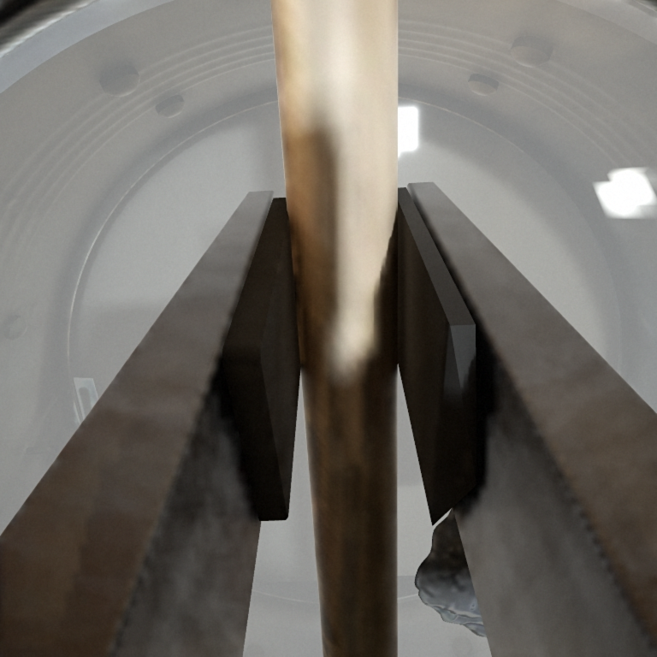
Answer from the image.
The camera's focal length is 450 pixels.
[request] I'd like to know which is nearer the camera: the point at (589, 525) or the wooden drumstick at (339, 275).
[reply] The point at (589, 525)
[request] Tell me the distance between the point at (546, 407) and the wooden drumstick at (339, 275).
[reply] 3.6 centimeters
[request] is the camera less than 5 centimeters away from the point at (134, 647)
[reply] Yes
